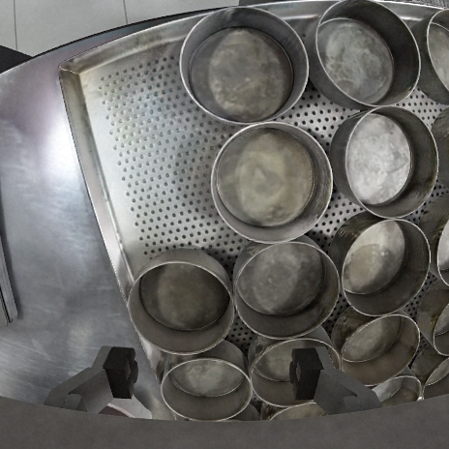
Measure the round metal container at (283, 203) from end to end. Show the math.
True size ≈ 6.6 cm
Opposite edges: (228, 225), (314, 139)
Apparent size = √((314 - 228)² + (225 - 139)²) = 122 px
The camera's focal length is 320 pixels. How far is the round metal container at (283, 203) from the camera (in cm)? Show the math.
Depth = focal length · true size / apparent size = 320 · 6.6 / 122 = 17.3 cm
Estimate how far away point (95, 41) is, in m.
0.15
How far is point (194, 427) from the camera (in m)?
0.08
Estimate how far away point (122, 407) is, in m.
0.22
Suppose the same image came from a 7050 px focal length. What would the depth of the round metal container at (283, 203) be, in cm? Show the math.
Depth = focal length · true size / apparent size = 7050 · 6.6 / 122 = 381.4 cm
